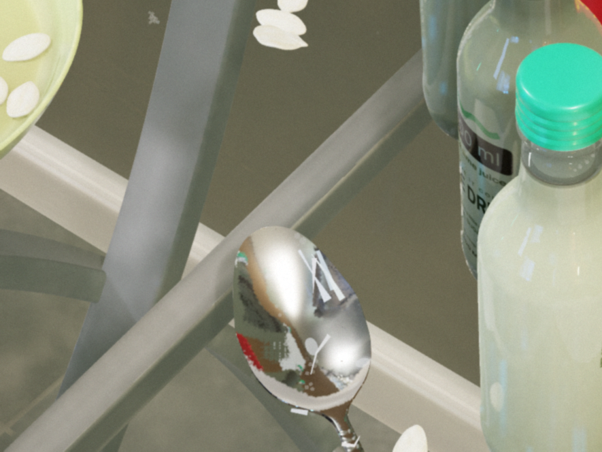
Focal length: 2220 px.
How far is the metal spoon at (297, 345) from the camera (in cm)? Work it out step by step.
Actual size ≈ 4.2 cm
Edges: (247, 362), (366, 322)
Size in the image = sqrt((366 - 247)^2 + (362 - 322)^2) = 126 px
Depth = focal length * actual size / size in the image = 2220 * 4.2 / 126 = 74.0 cm
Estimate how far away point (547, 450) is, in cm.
67.5
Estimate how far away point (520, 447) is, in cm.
67.9
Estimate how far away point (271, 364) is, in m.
0.729
